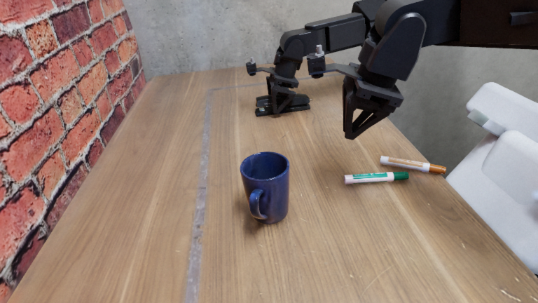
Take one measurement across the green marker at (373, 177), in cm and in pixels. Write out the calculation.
Actual span ~ 9.3 cm
Endpoints: (344, 179), (393, 176)
Apparent span = sqrt((393 - 344)**2 + (179 - 176)**2) = 49 px
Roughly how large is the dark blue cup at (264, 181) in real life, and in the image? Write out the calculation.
Actual span ~ 12.3 cm
Endpoints: (264, 151), (264, 224)
Apparent span = 224 - 151 = 73 px
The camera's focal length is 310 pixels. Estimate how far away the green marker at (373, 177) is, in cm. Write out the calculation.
Depth = focal length * actual span / apparent span = 310 * 9.3 / 49 = 58.8 cm
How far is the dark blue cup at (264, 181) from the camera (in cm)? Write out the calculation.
Depth = focal length * actual span / apparent span = 310 * 12.3 / 73 = 52.2 cm
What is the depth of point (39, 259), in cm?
51.4
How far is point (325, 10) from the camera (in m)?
1.211
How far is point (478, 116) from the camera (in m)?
0.793
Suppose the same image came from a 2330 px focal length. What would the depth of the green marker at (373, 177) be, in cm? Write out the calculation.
Depth = focal length * actual span / apparent span = 2330 * 9.3 / 49 = 442.2 cm
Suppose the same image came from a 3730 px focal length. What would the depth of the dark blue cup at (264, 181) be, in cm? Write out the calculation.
Depth = focal length * actual span / apparent span = 3730 * 12.3 / 73 = 628.5 cm
